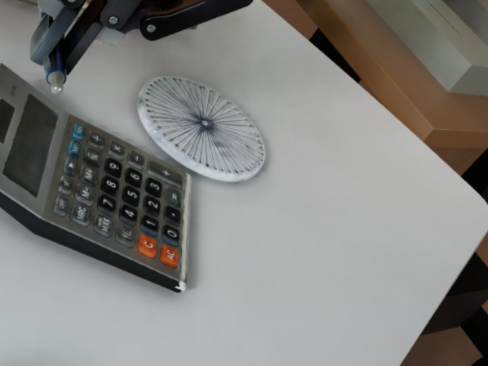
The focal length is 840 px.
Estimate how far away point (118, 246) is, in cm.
45.8
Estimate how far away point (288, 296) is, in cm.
52.4
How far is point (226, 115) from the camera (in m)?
0.63
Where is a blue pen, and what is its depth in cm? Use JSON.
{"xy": [52, 62], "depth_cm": 41.9}
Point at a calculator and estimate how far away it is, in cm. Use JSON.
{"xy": [2, 149], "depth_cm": 45.4}
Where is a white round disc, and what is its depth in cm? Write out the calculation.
Location: (233, 144)
Opposite edges: (142, 89), (260, 168)
Span in the image = √((260 - 142)² + (168 - 89)²) = 142 px
Physical span ≈ 10.1 cm
Distance from the camera = focal length · physical span / span in the image = 840 · 10.1 / 142 = 59.7 cm
